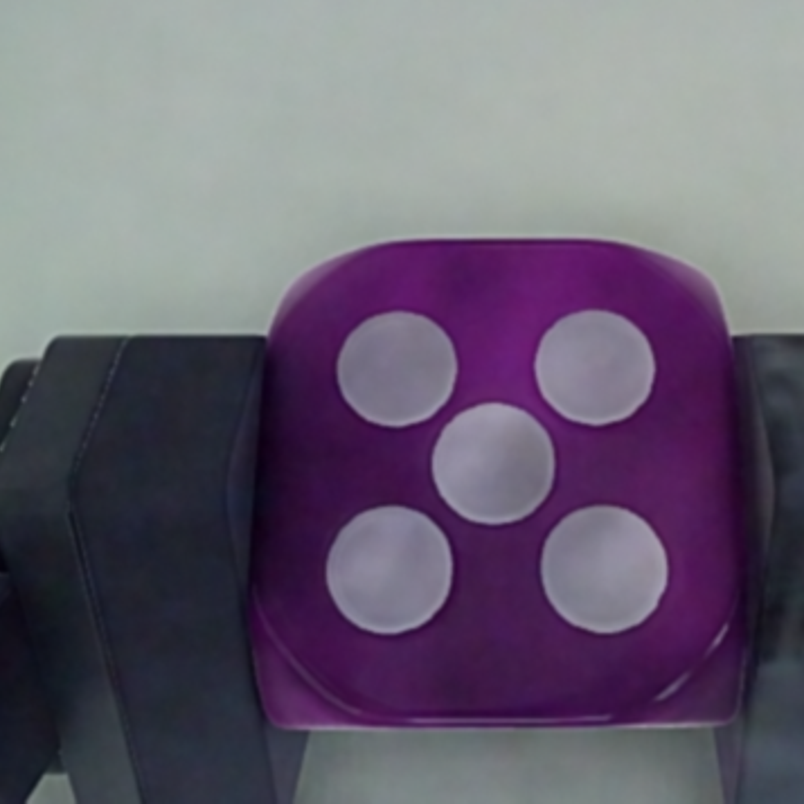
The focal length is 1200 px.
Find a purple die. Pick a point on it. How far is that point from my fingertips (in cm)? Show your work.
Where the fingertips would meet: at (513, 421), depth ≈ 11.2 cm
Purple die: at (489, 392), depth ≈ 8.7 cm
Forward = object depth - fingertip depth = 8.7 - 11.2 = -2.5 cm
Right of the fingertips ≈ -0.1 cm
Down from the fingertips ≈ -0.4 cm
Total distance = sqrt(forward^2 + right^2 + down^2) = sqrt((-2.5)^2 + (-0.1)^2 + (-0.4)^2) = 2.5 cm
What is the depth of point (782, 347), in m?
0.09
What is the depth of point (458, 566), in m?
0.08
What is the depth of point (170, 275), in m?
0.14
